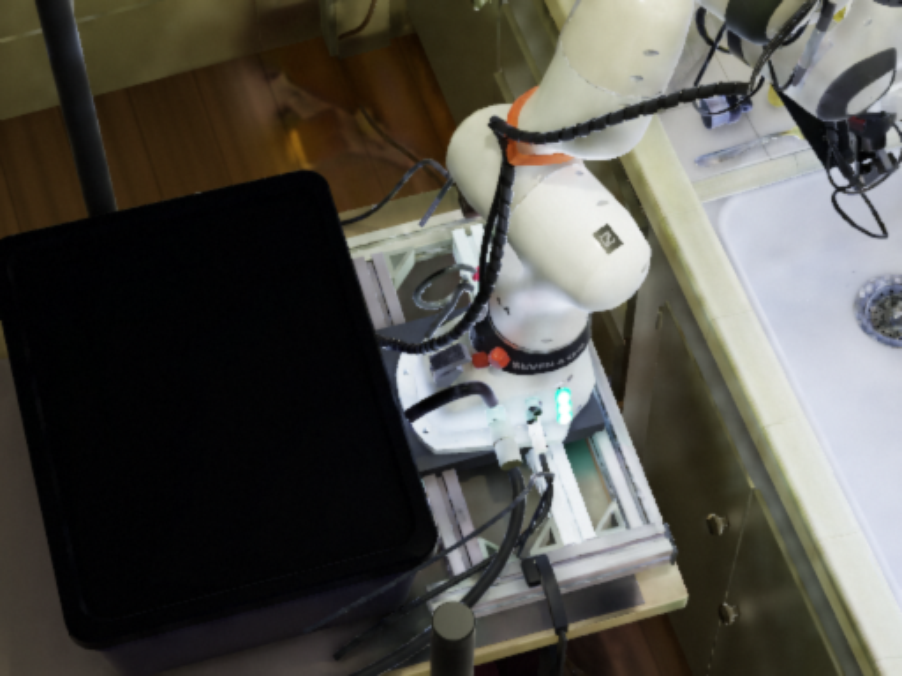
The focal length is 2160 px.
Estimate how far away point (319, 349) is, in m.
2.35
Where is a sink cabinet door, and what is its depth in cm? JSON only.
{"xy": [772, 629], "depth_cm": 270.8}
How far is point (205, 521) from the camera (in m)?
2.23
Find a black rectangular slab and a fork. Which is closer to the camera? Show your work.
Black rectangular slab: pixel (150, 396), depth ≈ 231.1 cm
Fork: pixel (719, 154), depth ≈ 270.7 cm
Compare the depths: 231.1 < 270.7
Closer to the camera: black rectangular slab
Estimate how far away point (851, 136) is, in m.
2.58
